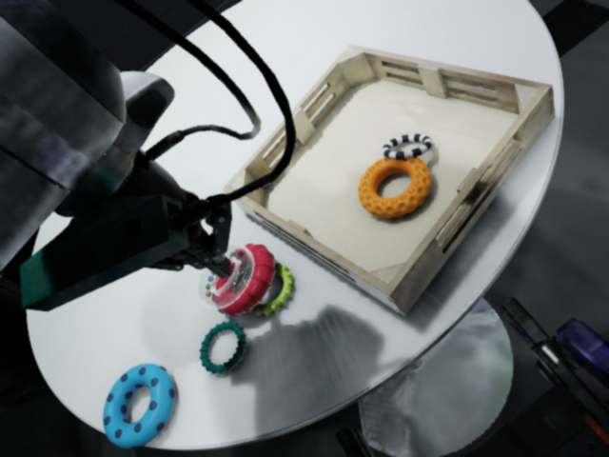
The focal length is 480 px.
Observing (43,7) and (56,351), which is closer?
(43,7)

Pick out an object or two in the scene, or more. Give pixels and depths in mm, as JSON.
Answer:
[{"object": "yellow green ring", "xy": [263, 307], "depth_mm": 572}, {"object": "orange ring", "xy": [376, 177], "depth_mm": 588}, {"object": "clear ring", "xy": [240, 277], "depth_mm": 544}, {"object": "blue ring", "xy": [114, 428], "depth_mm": 553}, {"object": "dark green ring", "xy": [238, 352], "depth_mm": 554}]

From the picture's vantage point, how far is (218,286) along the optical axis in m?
0.599

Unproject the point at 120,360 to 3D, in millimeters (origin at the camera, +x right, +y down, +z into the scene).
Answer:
(-246, 176, 646)

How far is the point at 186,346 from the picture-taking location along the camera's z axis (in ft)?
1.993

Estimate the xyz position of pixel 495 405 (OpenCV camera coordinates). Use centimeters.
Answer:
(54.2, 50.1, 137.2)

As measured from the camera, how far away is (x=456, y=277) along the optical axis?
496 mm

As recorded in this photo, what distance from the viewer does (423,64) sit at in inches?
23.93

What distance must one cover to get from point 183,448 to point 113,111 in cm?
41.4

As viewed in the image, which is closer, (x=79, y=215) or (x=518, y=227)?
(x=79, y=215)

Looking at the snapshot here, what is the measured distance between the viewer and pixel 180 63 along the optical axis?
1032 millimetres

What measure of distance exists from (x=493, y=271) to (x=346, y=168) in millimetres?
241

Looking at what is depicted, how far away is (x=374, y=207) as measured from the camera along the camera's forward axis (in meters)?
0.561

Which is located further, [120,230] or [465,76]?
[465,76]

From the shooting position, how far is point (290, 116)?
0.829 ft

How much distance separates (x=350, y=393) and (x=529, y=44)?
19.20 inches

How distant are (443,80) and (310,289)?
31.0 centimetres

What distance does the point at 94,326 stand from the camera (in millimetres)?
706
